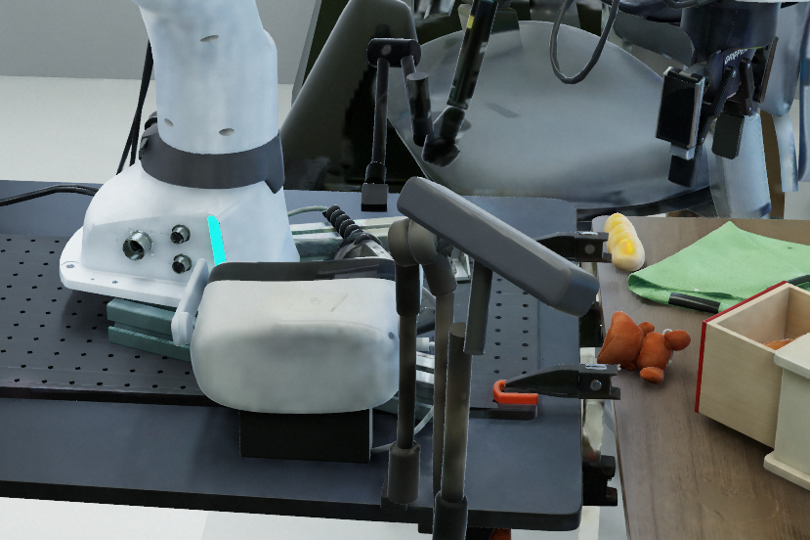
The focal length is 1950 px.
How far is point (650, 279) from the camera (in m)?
1.927
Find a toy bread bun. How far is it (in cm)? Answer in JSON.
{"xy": [626, 248], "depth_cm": 196.2}
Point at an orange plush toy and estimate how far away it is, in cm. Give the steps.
Pixel: (639, 353)
Edge pixels: (605, 334), (672, 358)
Size in pixels = √((672 − 605)² + (358 − 334)²) = 71 px
Physical size ≈ 6.5 cm
Distance = focal length × physical size ÷ size in pixels = 1950 × 6.5 ÷ 71 = 178.5 cm
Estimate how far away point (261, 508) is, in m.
1.597
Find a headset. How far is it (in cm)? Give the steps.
Pixel: (322, 307)
Edge pixels: (284, 262), (285, 413)
Size in pixels = √((285 − 284)² + (413 − 262)²) = 151 px
Physical size ≈ 12.5 cm
Distance = focal length × physical size ÷ size in pixels = 1950 × 12.5 ÷ 151 = 161.4 cm
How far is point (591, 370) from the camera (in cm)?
168.1
